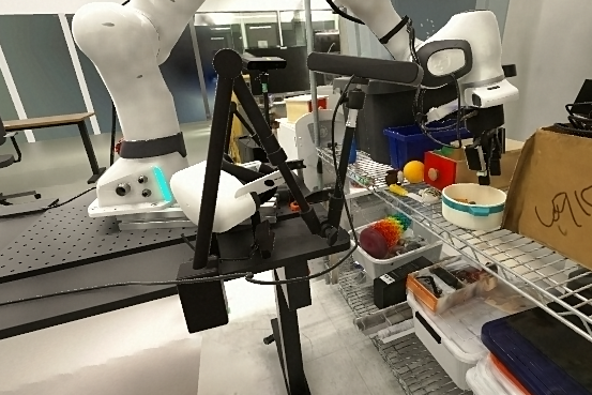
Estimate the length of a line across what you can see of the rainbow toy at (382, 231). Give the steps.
True size: about 13.6 cm
Endpoints: (373, 224), (397, 242)
Size in pixels = sqrt((397 - 373)^2 + (242 - 224)^2) = 30 px
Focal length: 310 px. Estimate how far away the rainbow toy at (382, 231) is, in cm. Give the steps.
Distance = focal length * true size / size in pixels = 310 * 13.6 / 30 = 140.5 cm
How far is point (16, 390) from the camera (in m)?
1.187
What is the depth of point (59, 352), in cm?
133.9
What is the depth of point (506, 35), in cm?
155.1
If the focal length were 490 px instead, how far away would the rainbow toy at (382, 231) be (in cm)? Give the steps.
Distance = focal length * true size / size in pixels = 490 * 13.6 / 30 = 222.1 cm
